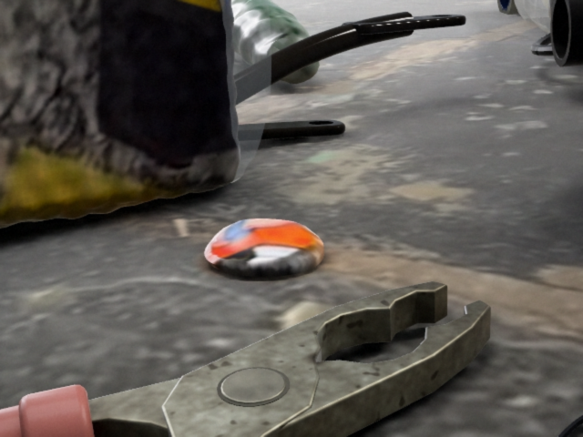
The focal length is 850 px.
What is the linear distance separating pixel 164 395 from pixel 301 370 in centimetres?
2.8

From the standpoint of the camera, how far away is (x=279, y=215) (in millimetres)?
294

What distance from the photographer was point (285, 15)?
507mm

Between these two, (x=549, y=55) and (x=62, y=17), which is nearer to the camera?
(x=62, y=17)

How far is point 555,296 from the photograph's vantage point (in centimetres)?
22.2

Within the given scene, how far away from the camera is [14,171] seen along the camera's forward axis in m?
0.271

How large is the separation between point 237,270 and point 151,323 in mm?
34

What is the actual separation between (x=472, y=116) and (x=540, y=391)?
249 mm

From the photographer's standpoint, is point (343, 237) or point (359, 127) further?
point (359, 127)

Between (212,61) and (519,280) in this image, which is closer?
(519,280)

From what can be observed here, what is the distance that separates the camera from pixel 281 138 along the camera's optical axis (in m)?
0.393

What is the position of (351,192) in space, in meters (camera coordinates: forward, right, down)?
(0.313, 0.022, -0.010)

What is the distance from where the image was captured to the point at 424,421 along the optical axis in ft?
0.566

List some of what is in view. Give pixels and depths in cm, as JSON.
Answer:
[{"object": "pink handled pliers", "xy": [254, 404], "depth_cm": 16.0}]

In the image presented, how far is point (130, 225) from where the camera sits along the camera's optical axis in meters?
0.294

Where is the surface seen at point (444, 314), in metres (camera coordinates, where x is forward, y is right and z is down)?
(0.207, 0.038, 0.024)

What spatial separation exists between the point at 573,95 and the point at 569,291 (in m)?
0.243

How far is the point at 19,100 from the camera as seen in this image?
26.6 cm
